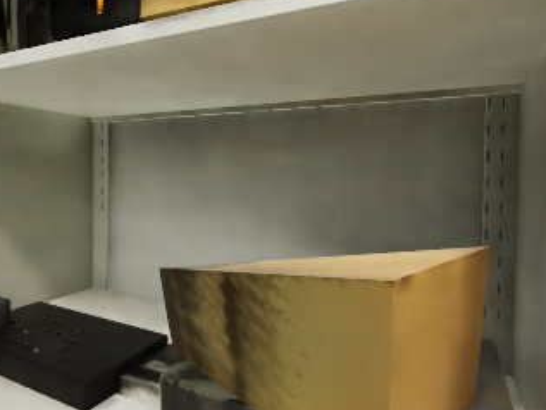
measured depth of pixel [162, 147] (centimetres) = 81.8
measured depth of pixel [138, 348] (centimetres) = 53.7
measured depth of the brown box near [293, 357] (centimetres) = 29.2
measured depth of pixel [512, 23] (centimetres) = 31.6
